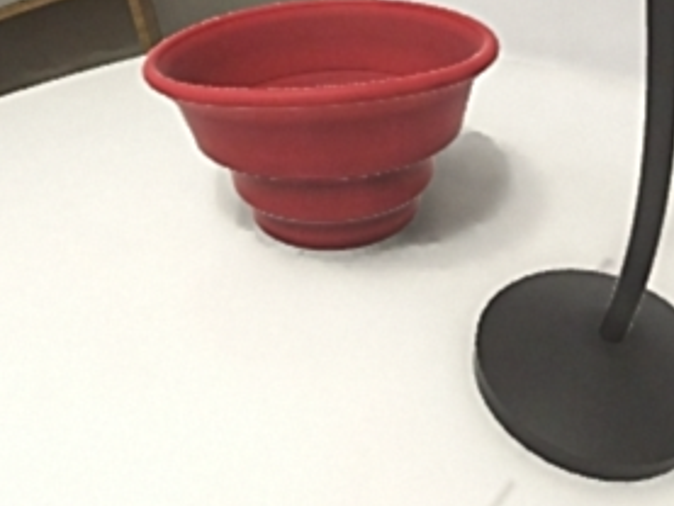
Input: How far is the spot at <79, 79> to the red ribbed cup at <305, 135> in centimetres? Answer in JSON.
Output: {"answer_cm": 40.5}
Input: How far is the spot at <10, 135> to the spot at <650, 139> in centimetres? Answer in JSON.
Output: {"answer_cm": 43.0}
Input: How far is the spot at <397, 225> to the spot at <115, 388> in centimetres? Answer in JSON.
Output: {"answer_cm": 12.6}
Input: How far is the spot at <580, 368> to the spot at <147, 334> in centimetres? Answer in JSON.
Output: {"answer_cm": 14.7}
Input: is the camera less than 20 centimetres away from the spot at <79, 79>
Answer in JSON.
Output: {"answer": false}
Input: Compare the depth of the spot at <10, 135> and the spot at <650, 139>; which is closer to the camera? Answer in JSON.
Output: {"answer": "spot at <650, 139>"}
